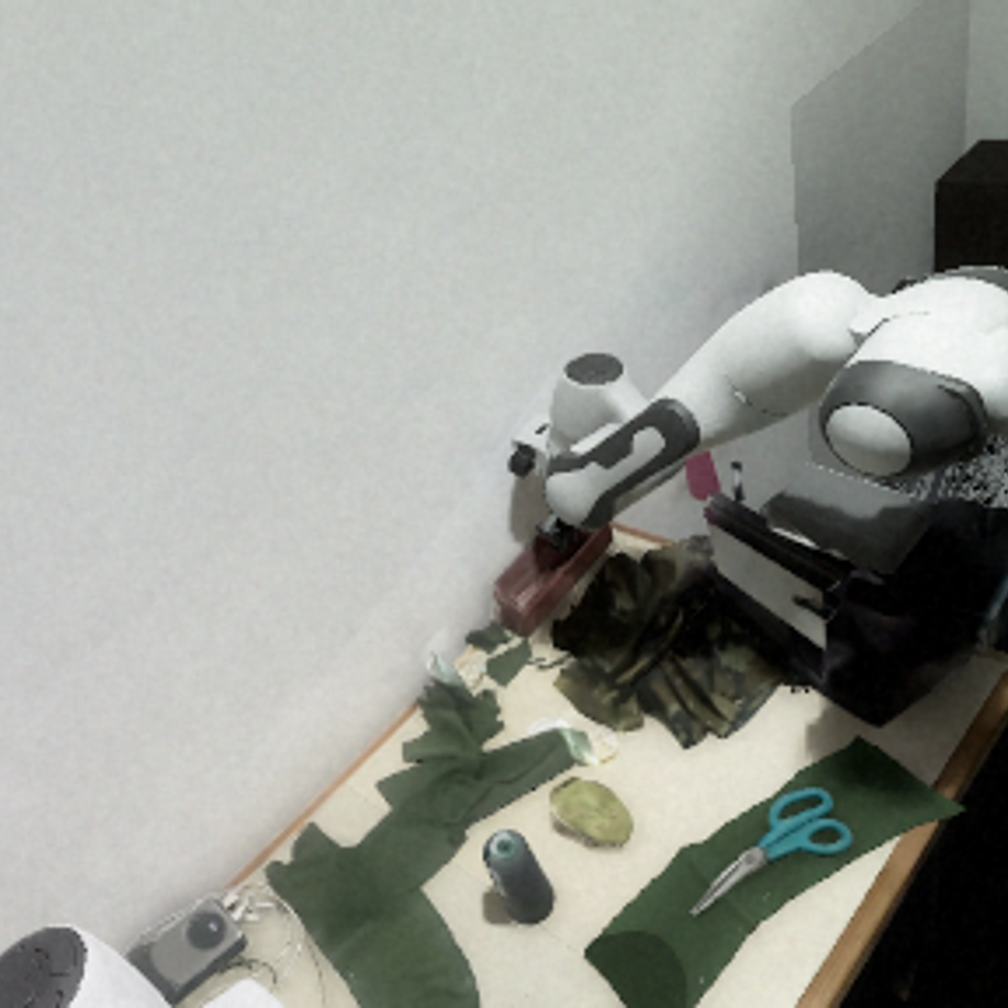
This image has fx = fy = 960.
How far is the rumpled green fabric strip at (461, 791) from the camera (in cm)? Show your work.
Real size ≈ 27.3 cm
Edges: (372, 853), (549, 731)
Size in the image = √((549 − 372)² + (853 − 731)²) = 215 px
Depth = focal length × real size / size in the image = 960 × 27.3 / 215 = 121.9 cm
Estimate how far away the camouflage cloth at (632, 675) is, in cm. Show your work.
Real size ≈ 24.4 cm
Edges: (578, 713), (727, 611)
Size in the image = √((727 − 578)² + (713 − 611)²) = 181 px
Depth = focal length × real size / size in the image = 960 × 24.4 / 181 = 129.4 cm
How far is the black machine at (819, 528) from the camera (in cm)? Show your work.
Real size ≈ 25.4 cm
Edges: (707, 494), (906, 555)
Size in the image = √((906 − 707)² + (555 − 494)²) = 208 px
Depth = focal length × real size / size in the image = 960 × 25.4 / 208 = 117.2 cm
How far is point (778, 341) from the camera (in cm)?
83.7
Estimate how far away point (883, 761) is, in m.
1.08
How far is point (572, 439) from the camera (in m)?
1.19
